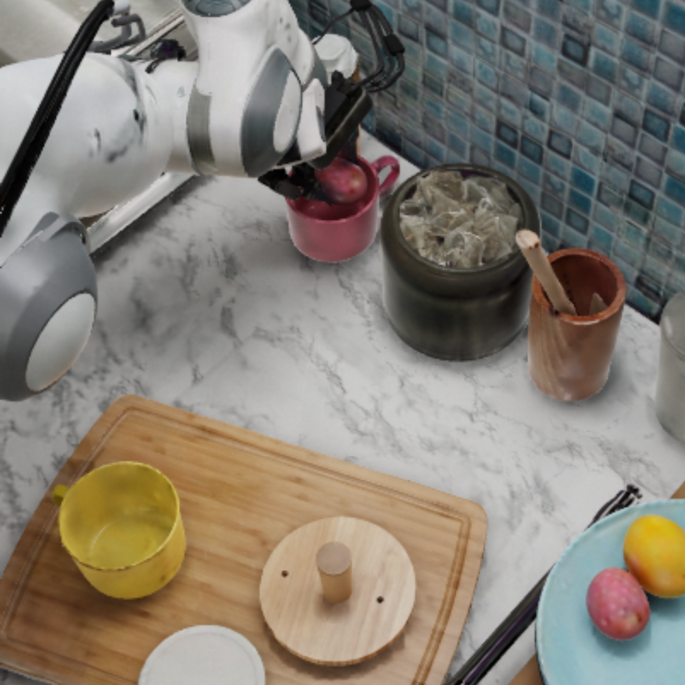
1. Would a ruler show the yellow container @ (135, 549) as wider than 6.2 cm? Yes or no?
Yes
2. depth of the round wooden lid @ (345, 579)
122 cm
3. Is the breadth of the pinkish red fruit @ (617, 595) smaller than 2 cm? Yes or no?
No
4. Along the viewing direction, how far away is the loose tea bag @ (499, 199)?
139 cm
